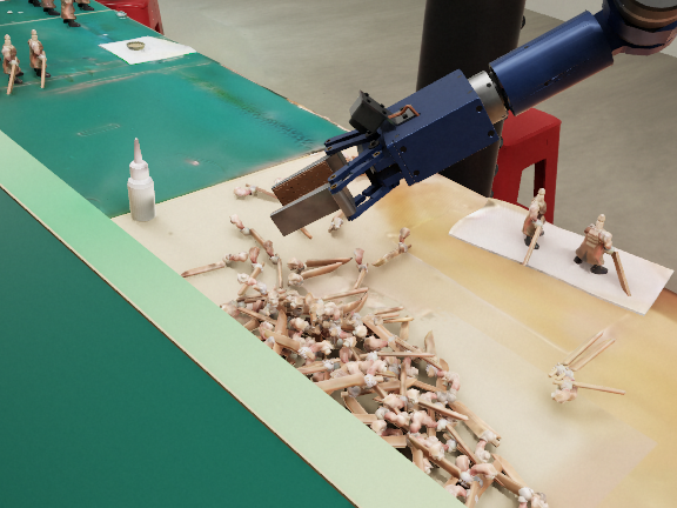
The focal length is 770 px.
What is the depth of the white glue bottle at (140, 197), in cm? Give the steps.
True size ≈ 5.9 cm
Edge pixels: (138, 165), (143, 222)
Size in pixels = √((143 - 138)² + (222 - 165)²) = 57 px
Depth = focal length × true size / size in pixels = 770 × 5.9 / 57 = 79.7 cm
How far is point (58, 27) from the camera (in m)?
1.236
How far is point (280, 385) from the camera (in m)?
0.465
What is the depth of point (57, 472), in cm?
39.9
